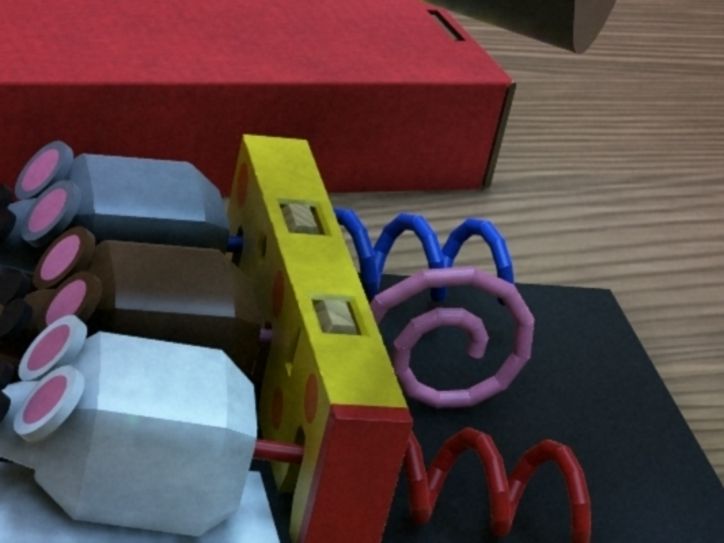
distance from the white mouse at (125, 401) to the spot at (450, 137) is roughly 9.7 in
The spot at (692, 361) and the spot at (583, 368) sit about 1.9 in from each other.
The distance from the camera to the spot at (450, 137) is 28.5 in.
Between the white mouse at (125, 401) and the spot at (127, 109), the one more in the foreground is the white mouse at (125, 401).
From the viewpoint of this photo, the spot at (556, 91) is 32.7 in away.
The range from the camera to the spot at (692, 361) is 26.5 in.
